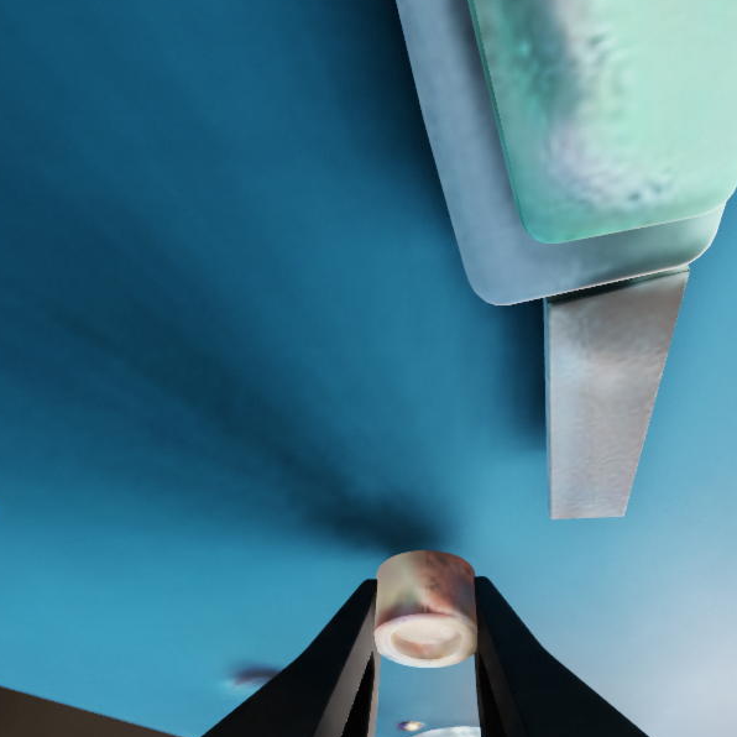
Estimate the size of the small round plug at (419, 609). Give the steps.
Real span ≈ 2.0 cm
Opposite edges: (375, 609), (476, 609)
Span in pixels = 476 - 375 = 101 px
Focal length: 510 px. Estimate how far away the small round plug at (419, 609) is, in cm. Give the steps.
Distance from the camera = focal length × real span / span in pixels = 510 × 2.0 / 101 = 10.1 cm
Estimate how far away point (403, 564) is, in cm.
10.5
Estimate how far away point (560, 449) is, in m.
0.078
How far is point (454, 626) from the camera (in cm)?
10.0
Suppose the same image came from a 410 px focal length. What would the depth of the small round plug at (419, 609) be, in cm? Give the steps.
Distance from the camera = focal length × real span / span in pixels = 410 × 2.0 / 101 = 8.1 cm
